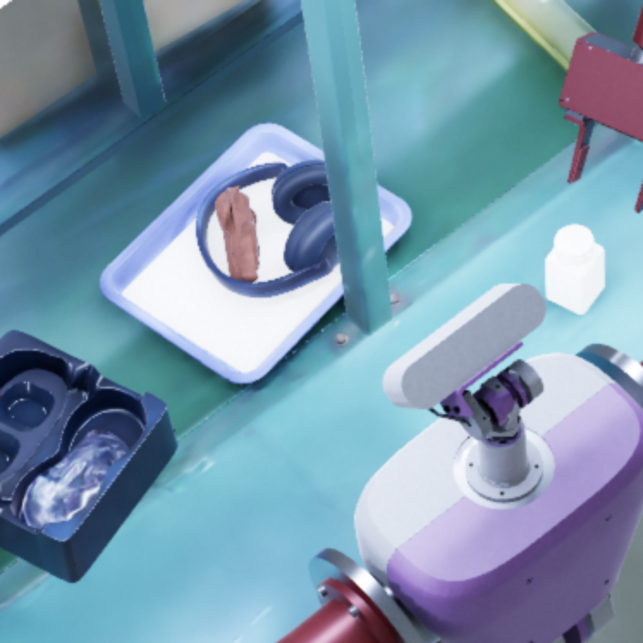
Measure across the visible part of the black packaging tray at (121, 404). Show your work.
True size ~ 21.2 cm
Edges: (7, 551), (97, 370)
Size in pixels = sqrt((97 - 7)**2 + (551 - 370)**2) = 202 px
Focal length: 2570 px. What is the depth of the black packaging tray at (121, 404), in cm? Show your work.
Distance from the camera = focal length * true size / size in pixels = 2570 * 21.2 / 202 = 269.7 cm
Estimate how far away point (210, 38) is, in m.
3.38
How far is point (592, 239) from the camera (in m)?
2.98
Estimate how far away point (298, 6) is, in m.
3.38
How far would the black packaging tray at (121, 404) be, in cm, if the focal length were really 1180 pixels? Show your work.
Distance from the camera = focal length * true size / size in pixels = 1180 * 21.2 / 202 = 123.8 cm
